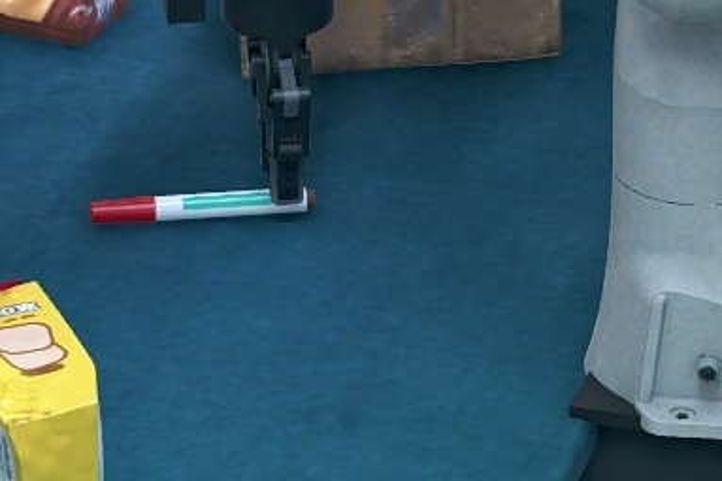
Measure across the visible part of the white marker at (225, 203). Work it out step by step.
True size ≈ 10.8 cm
Opposite edges: (156, 208), (316, 198)
Apparent size = sqrt((316 - 156)^2 + (208 - 198)^2) = 160 px
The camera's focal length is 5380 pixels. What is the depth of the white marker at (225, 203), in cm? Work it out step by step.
Depth = focal length * true size / apparent size = 5380 * 10.8 / 160 = 363.2 cm
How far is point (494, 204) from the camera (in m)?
3.629
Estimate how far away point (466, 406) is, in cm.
337.1
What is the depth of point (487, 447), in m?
3.322
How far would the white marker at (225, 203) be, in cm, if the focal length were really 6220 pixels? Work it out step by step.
Depth = focal length * true size / apparent size = 6220 * 10.8 / 160 = 419.9 cm
